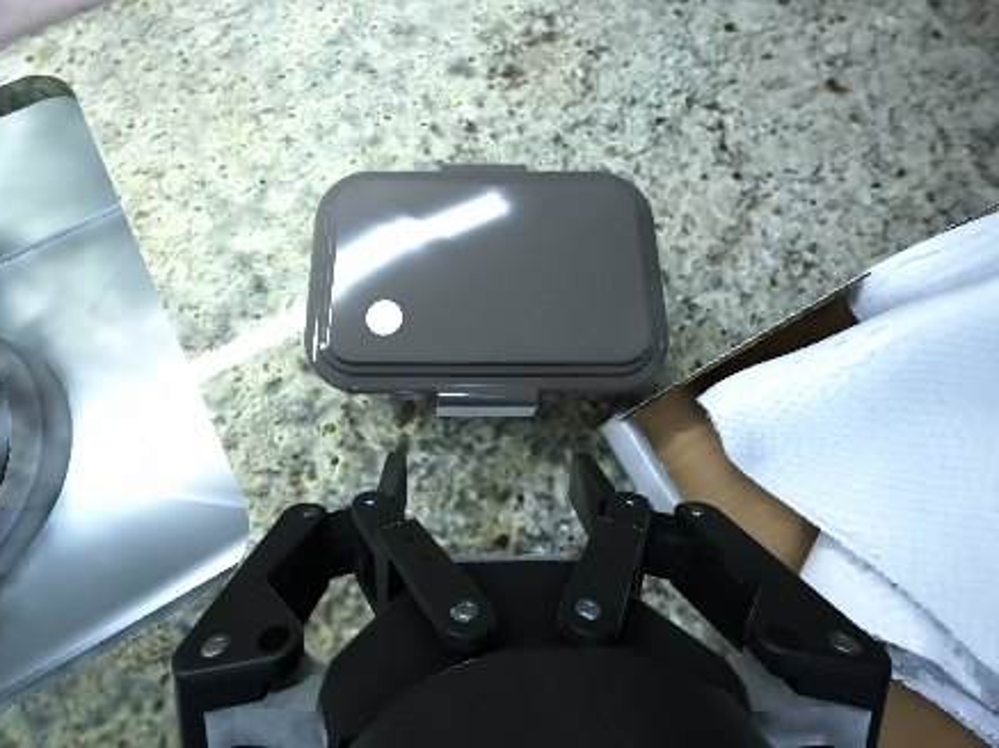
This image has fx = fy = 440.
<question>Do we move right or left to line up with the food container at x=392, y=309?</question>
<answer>Left.</answer>
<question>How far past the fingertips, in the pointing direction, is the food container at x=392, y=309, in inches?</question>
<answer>1.1 in.</answer>
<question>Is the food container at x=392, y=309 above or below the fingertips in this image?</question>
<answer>Above.</answer>
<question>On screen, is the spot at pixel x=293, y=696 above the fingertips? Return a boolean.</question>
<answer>False.</answer>
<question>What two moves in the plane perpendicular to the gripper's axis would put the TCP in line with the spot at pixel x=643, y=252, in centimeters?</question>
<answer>Right: 8.3 cm / up: 9.3 cm.</answer>
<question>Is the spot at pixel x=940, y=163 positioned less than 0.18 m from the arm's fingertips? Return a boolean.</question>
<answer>False</answer>
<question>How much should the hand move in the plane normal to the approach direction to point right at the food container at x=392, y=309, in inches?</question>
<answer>Left: 1.8 in / up: 2.6 in.</answer>
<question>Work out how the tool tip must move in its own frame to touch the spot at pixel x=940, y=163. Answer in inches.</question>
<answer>Right: 13.5 in / up: 6.3 in / forward: 6.1 in.</answer>
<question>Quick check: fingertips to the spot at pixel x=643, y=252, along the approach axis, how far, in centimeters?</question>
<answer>4.7 cm.</answer>
